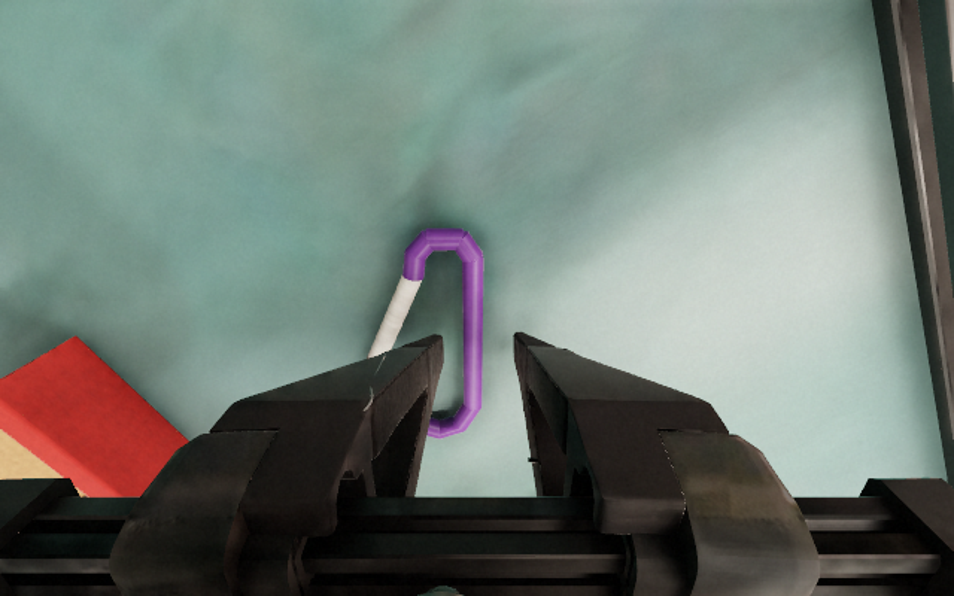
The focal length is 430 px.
how far forward must the claw go to be level with the surface at (58, 148) 0.9 centimeters.
To center the surface at (58, 148) on the gripper's axis, what sideways and vertical motion is required? 12.2 centimeters to the left and 6.3 centimeters up.
Side offset from my fingertips to the surface at (740, 125)? 7.8 centimeters to the right.
sideways and vertical correction to aim the gripper at the surface at (865, 298)? 13.8 centimeters to the right and 1.1 centimeters up.
How far is the surface at (740, 125) displaced vertically from the end effector's aim, in the end effector frame? 6.9 centimeters up.
